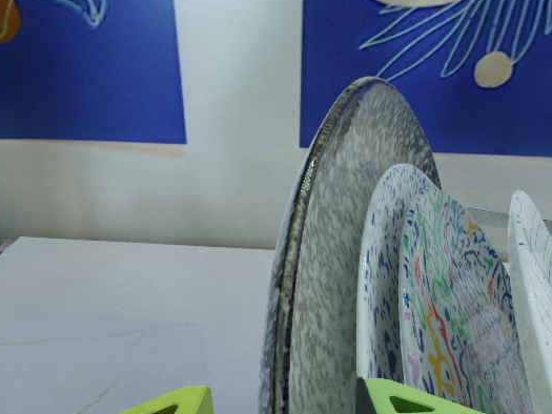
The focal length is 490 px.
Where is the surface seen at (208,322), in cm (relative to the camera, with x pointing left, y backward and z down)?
(6.5, -47.8, 11.2)

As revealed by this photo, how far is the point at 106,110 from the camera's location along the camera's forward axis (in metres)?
0.543

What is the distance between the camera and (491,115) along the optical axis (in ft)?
1.641

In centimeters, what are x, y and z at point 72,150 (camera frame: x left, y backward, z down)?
(23.3, -57.0, -6.4)

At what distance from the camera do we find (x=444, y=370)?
0.172 meters

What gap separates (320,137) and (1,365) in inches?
16.47

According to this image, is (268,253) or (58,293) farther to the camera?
(268,253)

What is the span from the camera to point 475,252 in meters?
0.274

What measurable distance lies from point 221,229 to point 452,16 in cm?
34.2

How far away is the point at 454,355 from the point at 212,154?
0.410m

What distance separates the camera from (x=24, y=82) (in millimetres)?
538

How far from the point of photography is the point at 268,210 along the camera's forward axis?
0.580 metres

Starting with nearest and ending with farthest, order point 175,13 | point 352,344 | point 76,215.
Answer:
point 352,344, point 175,13, point 76,215

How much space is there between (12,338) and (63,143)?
0.727ft

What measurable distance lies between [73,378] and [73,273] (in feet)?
0.535

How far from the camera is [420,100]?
0.501 metres

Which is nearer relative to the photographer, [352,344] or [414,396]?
[414,396]

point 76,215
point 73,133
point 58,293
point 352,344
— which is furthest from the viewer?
point 76,215

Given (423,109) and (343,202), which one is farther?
(423,109)

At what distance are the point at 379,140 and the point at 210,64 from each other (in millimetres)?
328

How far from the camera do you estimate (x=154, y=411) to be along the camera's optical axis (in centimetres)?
8.0

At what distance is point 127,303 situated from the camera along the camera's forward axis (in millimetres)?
505

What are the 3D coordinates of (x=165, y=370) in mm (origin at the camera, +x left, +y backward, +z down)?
(95, -423, 141)
